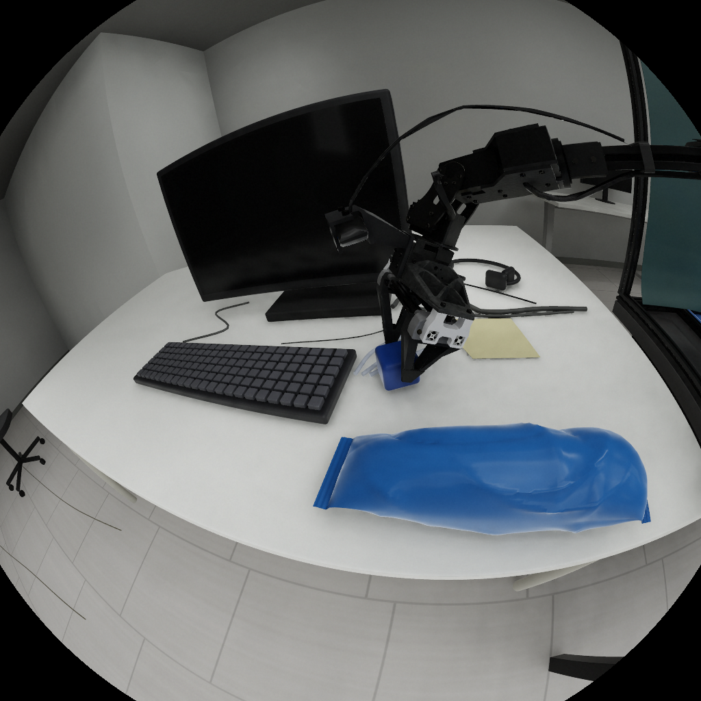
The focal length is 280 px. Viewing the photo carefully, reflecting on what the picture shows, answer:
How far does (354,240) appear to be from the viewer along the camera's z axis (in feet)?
0.70

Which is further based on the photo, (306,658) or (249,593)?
(249,593)

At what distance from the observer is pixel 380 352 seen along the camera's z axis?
0.34 m

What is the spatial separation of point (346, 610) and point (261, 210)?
1047 mm

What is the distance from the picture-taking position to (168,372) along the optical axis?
1.402ft

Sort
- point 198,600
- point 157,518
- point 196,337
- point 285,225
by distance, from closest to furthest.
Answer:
point 285,225, point 196,337, point 198,600, point 157,518

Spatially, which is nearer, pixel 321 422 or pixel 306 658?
pixel 321 422

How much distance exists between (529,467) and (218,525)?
0.28m

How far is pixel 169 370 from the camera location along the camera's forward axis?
430mm

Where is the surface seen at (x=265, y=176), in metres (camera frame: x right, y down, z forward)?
(-0.140, -0.287, 0.391)

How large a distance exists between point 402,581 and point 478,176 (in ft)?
3.18

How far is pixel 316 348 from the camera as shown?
1.310 feet

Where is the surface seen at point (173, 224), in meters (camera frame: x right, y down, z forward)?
(-0.370, -0.264, 0.470)

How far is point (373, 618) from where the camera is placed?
1.858ft

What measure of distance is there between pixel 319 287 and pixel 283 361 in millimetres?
242

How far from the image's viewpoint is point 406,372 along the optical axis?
0.30 metres

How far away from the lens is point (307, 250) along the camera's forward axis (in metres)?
0.46
